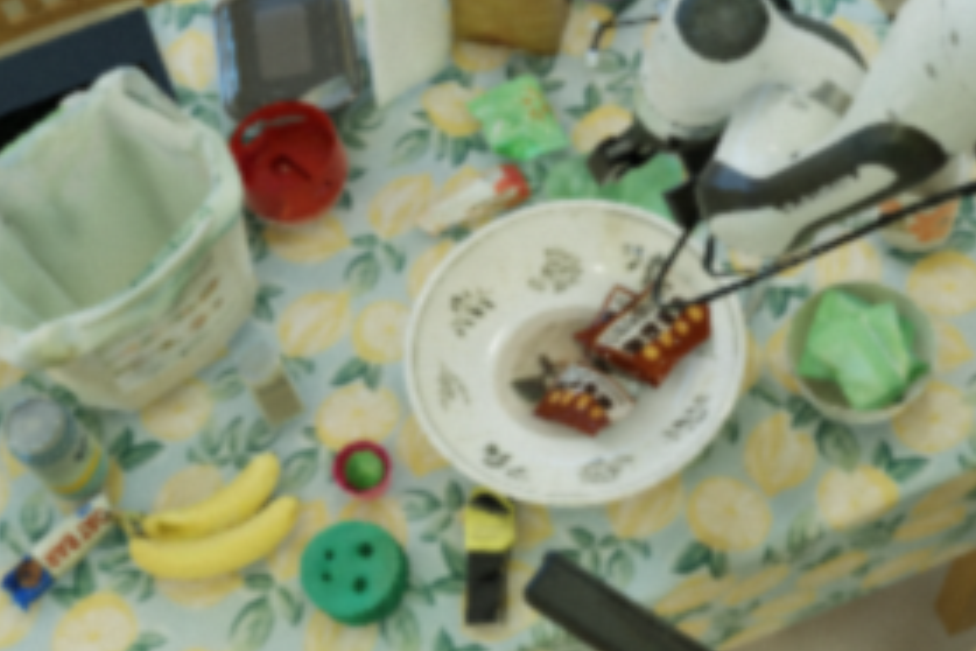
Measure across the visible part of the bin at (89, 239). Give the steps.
True span ≈ 29.2 cm
Edges: (28, 130), (177, 384)
Span in the image = sqrt((177 - 28)^2 + (384 - 130)^2) = 294 px
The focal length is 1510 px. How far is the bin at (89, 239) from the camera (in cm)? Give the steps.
Depth = focal length * true span / span in the image = 1510 * 29.2 / 294 = 150.0 cm
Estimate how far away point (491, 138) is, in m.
1.639
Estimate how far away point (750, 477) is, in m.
1.459
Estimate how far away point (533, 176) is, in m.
1.636
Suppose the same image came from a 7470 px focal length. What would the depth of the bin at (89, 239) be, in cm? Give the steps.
Depth = focal length * true span / span in the image = 7470 * 29.2 / 294 = 741.9 cm
